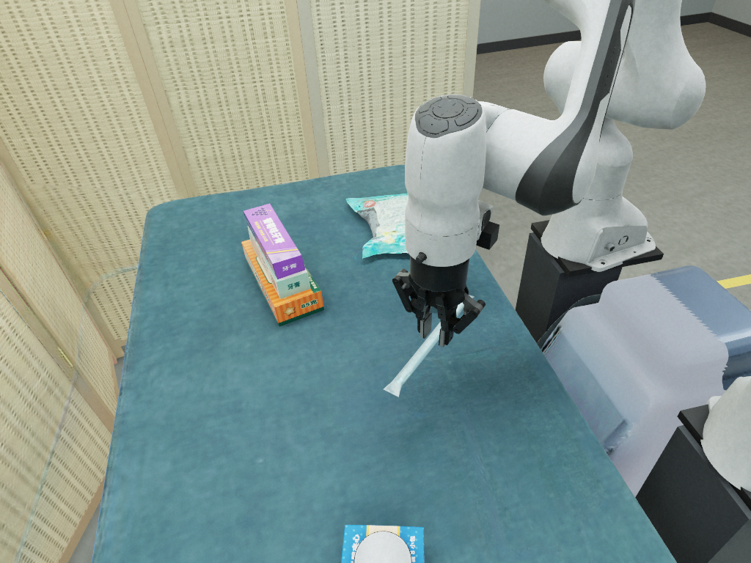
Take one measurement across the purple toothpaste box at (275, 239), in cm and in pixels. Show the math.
Physical span: about 5.8 cm
Edge pixels: (260, 248), (288, 233)
Span in the image = sqrt((288 - 260)^2 + (248 - 233)^2) = 32 px
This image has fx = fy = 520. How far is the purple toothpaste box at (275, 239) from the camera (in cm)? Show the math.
Distance = focal length * physical span / span in the image = 520 * 5.8 / 32 = 94.2 cm
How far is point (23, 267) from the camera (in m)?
1.311
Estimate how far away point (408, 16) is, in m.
1.440
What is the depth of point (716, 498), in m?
0.708
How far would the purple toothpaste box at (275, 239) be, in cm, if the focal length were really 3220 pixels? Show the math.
Distance = focal length * physical span / span in the image = 3220 * 5.8 / 32 = 583.6 cm
